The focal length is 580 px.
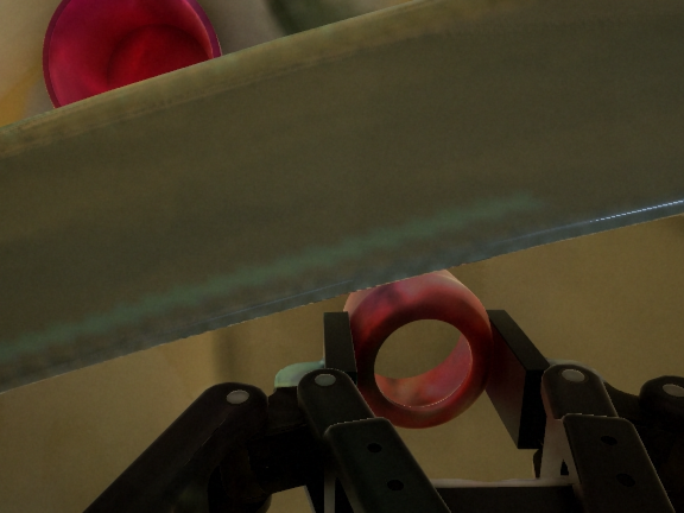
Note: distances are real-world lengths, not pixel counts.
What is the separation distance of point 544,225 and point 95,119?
0.02 metres

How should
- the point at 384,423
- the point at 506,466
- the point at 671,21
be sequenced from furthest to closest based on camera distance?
the point at 506,466
the point at 384,423
the point at 671,21

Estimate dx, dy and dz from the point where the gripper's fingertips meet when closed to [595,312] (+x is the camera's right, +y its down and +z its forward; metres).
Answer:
(0.077, -0.003, 0.056)

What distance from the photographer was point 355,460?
0.09 meters

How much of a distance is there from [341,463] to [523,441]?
64mm

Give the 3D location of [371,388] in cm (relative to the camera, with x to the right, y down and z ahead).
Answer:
(0.8, 3.6, 15.6)

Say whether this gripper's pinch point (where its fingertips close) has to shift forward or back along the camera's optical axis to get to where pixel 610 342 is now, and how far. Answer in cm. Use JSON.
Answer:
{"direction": "forward", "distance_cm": 5.8}

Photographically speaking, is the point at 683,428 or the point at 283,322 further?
the point at 283,322

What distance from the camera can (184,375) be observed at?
0.19m

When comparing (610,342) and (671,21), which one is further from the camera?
(610,342)

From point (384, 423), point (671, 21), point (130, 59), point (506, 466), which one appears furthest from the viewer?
point (506, 466)

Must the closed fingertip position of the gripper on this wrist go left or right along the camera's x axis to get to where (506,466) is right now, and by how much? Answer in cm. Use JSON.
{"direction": "right", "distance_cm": 4.6}

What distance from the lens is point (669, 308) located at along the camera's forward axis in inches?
8.95

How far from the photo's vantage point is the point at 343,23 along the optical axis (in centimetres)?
2.2

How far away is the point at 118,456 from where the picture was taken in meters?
0.15

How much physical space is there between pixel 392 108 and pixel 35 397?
12.0 cm

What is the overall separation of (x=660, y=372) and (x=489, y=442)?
0.07 metres

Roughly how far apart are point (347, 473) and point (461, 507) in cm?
1.8

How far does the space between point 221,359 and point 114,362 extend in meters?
0.08

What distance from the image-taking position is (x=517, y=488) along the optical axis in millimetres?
95

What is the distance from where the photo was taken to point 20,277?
22 millimetres

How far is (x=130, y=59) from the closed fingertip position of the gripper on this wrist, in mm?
146

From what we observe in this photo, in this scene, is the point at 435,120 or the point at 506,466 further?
the point at 506,466

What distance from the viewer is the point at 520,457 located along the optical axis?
0.772ft

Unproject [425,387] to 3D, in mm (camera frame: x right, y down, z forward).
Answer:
(26, 41, 182)

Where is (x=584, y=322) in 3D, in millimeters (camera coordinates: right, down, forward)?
(94, 26, 228)

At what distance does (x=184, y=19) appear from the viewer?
0.664 ft
